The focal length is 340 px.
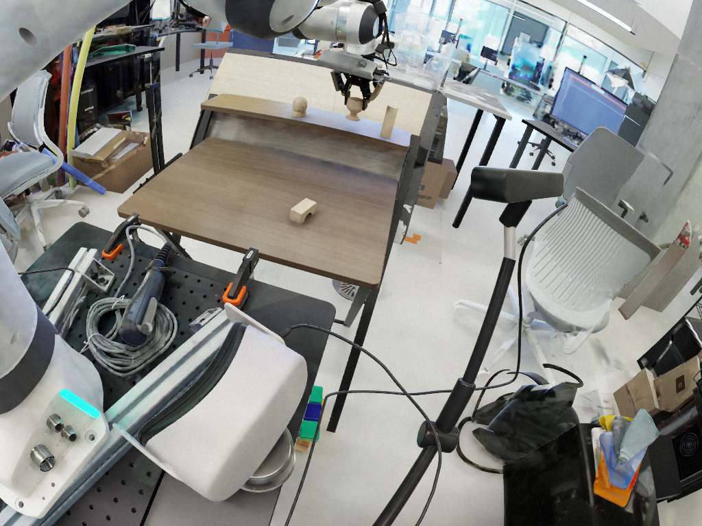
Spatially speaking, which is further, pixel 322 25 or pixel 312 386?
pixel 322 25

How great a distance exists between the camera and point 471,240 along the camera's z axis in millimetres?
2109

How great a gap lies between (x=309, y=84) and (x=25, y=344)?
1.019 metres

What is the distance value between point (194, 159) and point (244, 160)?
149 mm

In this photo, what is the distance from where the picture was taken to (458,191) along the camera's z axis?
2605 millimetres

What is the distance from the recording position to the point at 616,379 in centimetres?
143.6

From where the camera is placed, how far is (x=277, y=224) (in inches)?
28.05

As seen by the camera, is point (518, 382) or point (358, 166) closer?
point (358, 166)

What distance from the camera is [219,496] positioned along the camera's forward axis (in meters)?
0.227

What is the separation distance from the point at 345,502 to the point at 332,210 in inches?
35.24

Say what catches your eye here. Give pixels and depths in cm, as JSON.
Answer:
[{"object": "vr headset", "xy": [184, 435], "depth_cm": 22.4}, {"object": "backpack", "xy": [511, 418], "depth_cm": 105.0}, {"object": "wooden arch block", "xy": [305, 205], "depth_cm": 73.4}]

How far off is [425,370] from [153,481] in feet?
3.906

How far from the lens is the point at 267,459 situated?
30.4 centimetres

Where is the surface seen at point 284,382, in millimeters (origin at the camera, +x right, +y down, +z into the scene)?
(-58, 104, 276)

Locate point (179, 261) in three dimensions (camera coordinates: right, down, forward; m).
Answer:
(-0.307, -0.002, 0.549)

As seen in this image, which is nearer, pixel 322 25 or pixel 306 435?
pixel 322 25

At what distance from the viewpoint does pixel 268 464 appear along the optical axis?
30.1cm

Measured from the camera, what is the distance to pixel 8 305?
0.164 meters
